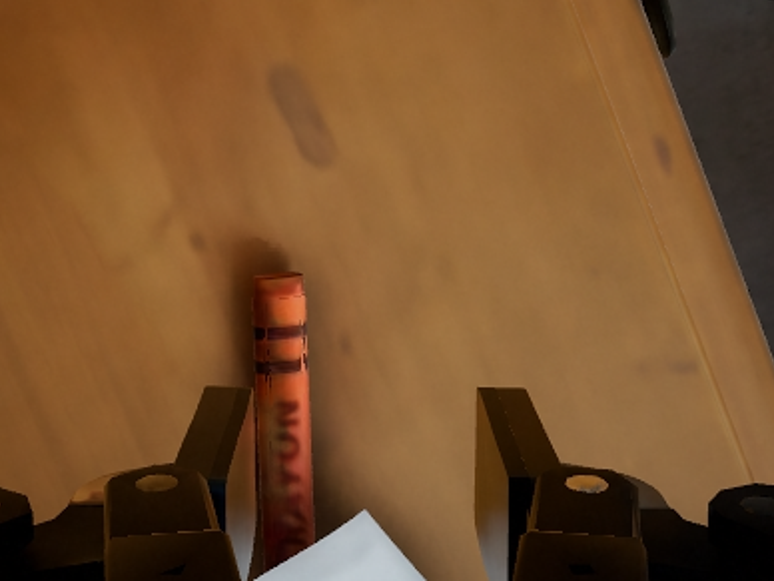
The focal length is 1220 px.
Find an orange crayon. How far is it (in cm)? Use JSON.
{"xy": [278, 334], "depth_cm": 22.6}
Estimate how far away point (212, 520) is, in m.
0.13
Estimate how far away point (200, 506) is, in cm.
13.2
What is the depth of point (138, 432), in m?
0.24
